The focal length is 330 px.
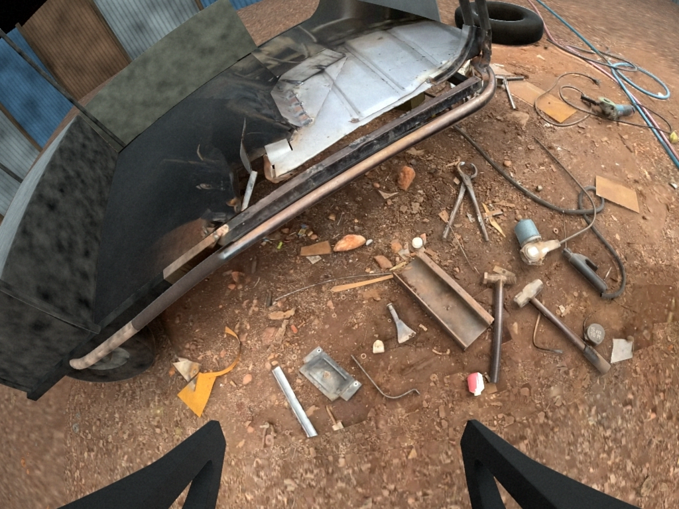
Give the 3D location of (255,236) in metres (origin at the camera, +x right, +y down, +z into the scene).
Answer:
(-0.163, -0.035, 0.616)

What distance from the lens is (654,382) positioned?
0.614m

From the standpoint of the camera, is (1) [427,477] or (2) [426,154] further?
(2) [426,154]

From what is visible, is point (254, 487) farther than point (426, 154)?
No

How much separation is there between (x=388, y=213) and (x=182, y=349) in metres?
0.920

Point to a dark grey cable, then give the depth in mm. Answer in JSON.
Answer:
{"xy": [465, 137], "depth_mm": 1257}

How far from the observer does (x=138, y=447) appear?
0.913 meters

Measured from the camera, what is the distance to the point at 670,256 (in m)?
0.770

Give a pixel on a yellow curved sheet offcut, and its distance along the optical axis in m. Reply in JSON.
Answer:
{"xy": [194, 395], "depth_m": 0.977}

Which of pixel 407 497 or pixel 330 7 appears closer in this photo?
pixel 407 497

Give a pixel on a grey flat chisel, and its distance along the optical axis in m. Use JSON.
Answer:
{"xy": [404, 333], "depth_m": 0.929}

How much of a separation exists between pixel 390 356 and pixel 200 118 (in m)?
1.059

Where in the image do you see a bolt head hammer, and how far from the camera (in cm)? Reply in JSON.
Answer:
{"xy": [498, 329], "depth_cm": 84.0}

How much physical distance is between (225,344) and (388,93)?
0.935 m

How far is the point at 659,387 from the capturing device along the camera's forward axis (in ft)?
1.967

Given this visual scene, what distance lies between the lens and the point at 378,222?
1.157 meters

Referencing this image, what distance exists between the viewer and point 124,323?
0.706 meters

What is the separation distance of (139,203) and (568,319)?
1.418 m

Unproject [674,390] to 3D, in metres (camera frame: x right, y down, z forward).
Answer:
(1.069, 0.435, 0.569)

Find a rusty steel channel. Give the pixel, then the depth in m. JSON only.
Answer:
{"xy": [423, 280], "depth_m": 0.997}

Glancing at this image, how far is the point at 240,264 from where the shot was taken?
1.213 meters

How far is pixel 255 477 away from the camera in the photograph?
80.2cm

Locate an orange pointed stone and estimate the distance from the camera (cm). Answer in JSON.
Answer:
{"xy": [358, 241], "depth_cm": 110.5}
